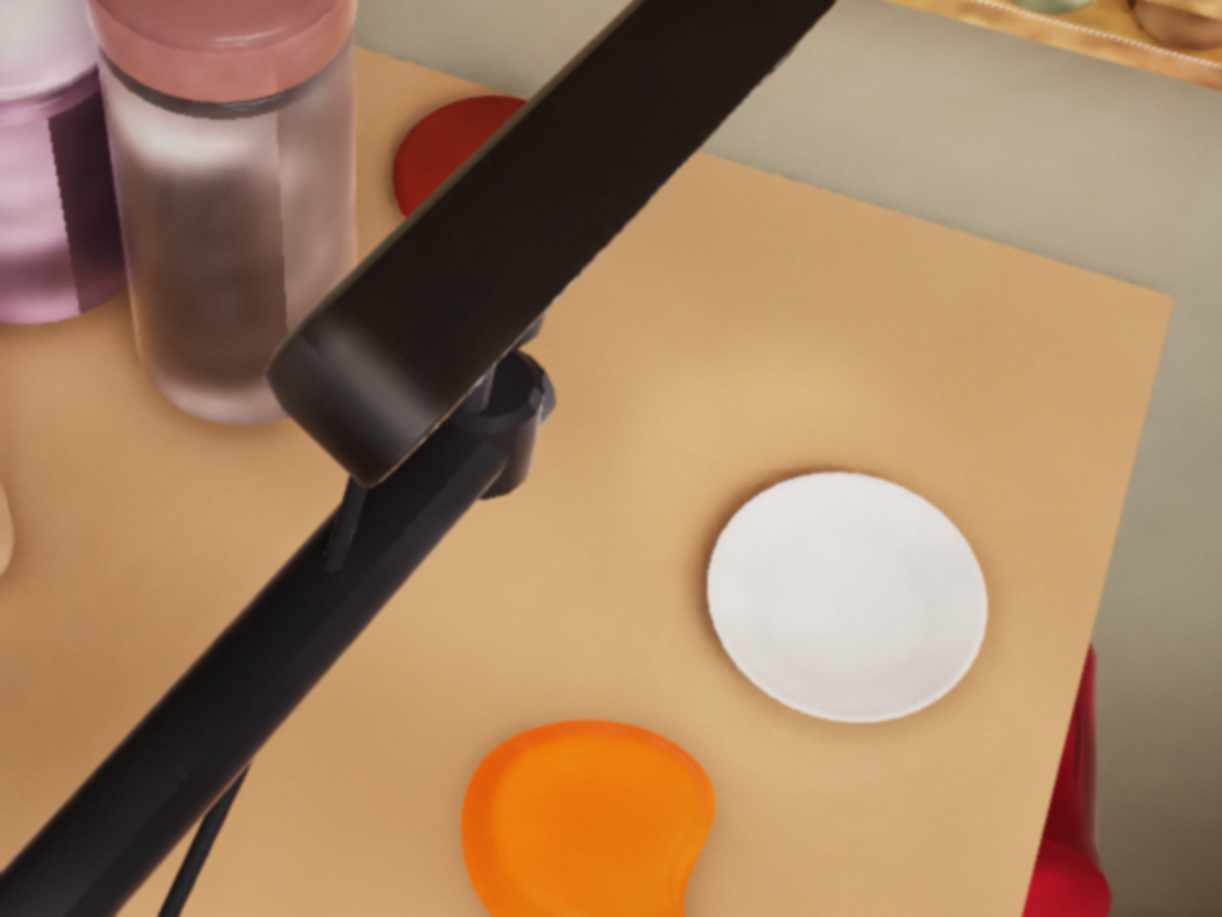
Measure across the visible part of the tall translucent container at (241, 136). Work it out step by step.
Physical span ≈ 7.4 cm
Edges: (108, 136), (355, 136)
Span in the image = 355 - 108 = 247 px
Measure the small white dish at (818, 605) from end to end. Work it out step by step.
Physical span ≈ 9.4 cm
Edges: (707, 597), (986, 597)
Span in the image = 986 - 707 = 279 px
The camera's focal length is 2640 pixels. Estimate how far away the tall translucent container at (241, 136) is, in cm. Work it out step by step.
Distance = focal length × physical span / span in the image = 2640 × 7.4 / 247 = 79.1 cm
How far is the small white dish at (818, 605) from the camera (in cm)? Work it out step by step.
Distance = focal length × physical span / span in the image = 2640 × 9.4 / 279 = 88.9 cm
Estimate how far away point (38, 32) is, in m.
0.82
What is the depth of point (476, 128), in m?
0.97
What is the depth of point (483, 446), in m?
0.63
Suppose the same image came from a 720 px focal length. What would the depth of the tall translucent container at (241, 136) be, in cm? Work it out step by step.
Distance = focal length × physical span / span in the image = 720 × 7.4 / 247 = 21.6 cm
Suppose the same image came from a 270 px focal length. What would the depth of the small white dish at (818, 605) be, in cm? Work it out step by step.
Distance = focal length × physical span / span in the image = 270 × 9.4 / 279 = 9.1 cm
